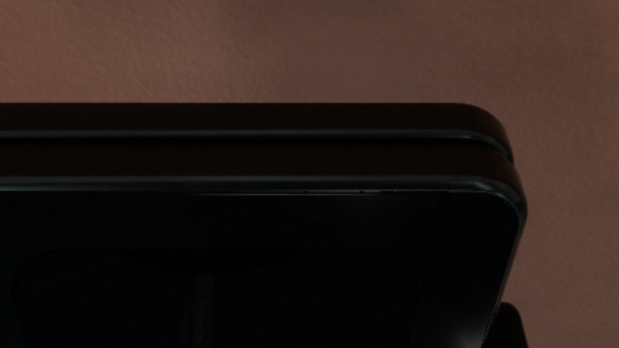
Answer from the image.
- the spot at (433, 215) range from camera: 10 centimetres
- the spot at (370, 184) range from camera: 10 centimetres
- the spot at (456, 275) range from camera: 11 centimetres
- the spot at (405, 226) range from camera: 10 centimetres
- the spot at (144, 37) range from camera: 19 centimetres
